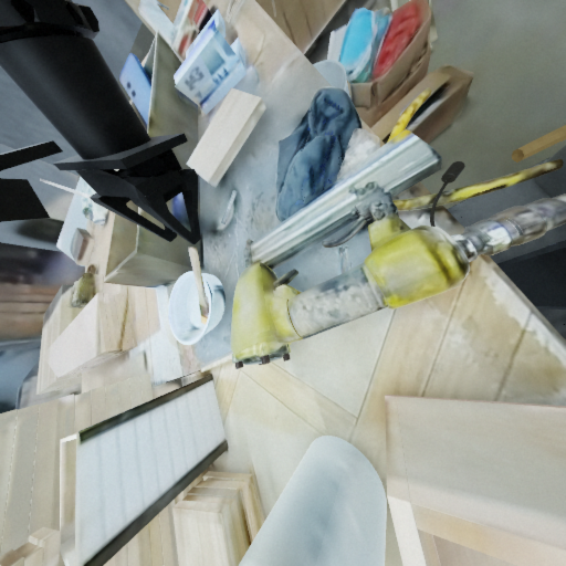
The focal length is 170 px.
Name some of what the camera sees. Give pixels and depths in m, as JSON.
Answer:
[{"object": "long yellow strip", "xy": [452, 194], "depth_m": 0.148}, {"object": "small wooden block", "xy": [243, 114], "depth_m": 0.270}, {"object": "dark blue rag", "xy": [325, 136], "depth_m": 0.203}, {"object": "white slatted box", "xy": [94, 514], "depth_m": 0.151}, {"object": "blue white box", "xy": [223, 62], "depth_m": 0.305}]

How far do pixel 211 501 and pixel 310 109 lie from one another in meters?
0.484

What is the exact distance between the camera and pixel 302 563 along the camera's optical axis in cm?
9.2

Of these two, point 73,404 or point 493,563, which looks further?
point 73,404

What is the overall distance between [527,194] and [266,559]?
782 mm

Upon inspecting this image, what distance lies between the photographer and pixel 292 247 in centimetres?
19.6

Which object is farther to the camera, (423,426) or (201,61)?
(201,61)

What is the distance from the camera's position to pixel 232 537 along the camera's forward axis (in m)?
0.169

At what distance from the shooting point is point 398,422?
121 millimetres

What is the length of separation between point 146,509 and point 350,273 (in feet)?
1.019

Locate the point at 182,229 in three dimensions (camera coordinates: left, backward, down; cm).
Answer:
(11.6, -19.6, -6.2)

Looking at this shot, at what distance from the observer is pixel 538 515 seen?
6.2cm

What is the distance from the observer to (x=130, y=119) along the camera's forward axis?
0.446 feet

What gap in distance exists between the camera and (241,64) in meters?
0.314

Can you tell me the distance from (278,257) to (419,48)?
983 millimetres

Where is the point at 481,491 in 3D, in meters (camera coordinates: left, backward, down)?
(-0.085, -0.072, 0.089)

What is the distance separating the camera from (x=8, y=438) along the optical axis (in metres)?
0.236
